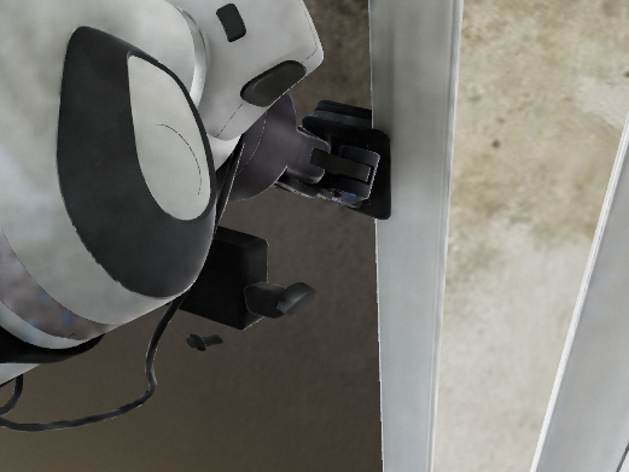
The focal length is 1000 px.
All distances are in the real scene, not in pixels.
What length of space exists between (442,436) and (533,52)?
3.249ft

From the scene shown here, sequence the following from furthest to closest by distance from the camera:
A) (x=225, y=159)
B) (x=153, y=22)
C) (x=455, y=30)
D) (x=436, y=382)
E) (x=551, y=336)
1. (x=551, y=336)
2. (x=436, y=382)
3. (x=455, y=30)
4. (x=225, y=159)
5. (x=153, y=22)

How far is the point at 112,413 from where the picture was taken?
566 millimetres

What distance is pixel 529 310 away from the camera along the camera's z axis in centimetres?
187.0

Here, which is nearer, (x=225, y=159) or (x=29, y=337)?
(x=29, y=337)

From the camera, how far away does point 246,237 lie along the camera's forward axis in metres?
0.502

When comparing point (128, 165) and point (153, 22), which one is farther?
point (153, 22)

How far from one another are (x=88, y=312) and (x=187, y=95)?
101 mm

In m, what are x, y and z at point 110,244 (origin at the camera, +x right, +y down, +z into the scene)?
(-0.074, 0.003, 0.370)

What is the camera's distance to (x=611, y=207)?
450mm

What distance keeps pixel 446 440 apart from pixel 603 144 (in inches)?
30.29

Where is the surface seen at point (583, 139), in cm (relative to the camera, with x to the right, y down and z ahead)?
(57.3, -20.6, 211.8)

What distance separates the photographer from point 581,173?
2.062 metres

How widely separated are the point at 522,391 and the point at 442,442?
0.174 metres

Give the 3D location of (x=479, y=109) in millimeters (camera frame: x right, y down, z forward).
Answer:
(363, -278, 2191)

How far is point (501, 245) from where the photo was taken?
1.965 metres

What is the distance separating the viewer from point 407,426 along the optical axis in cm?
94.3

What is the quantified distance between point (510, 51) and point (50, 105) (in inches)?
79.88

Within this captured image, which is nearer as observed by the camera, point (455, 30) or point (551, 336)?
point (455, 30)

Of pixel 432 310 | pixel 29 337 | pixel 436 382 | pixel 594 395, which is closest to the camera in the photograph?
pixel 29 337

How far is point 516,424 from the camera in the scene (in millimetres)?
1732

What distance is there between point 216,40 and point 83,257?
159mm

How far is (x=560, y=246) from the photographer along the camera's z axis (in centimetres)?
195.3
